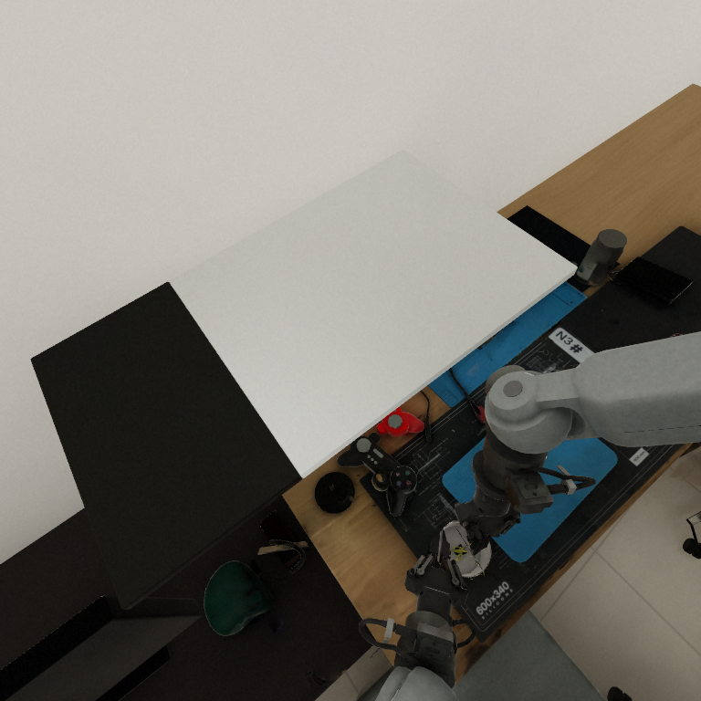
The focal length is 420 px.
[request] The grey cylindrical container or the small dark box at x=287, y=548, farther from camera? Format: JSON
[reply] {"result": "grey cylindrical container"}
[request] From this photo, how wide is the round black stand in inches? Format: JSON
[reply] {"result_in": 3.1}
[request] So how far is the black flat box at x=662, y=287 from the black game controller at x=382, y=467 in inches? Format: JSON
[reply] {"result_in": 31.4}
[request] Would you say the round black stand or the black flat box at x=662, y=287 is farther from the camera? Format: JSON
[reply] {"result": "black flat box"}
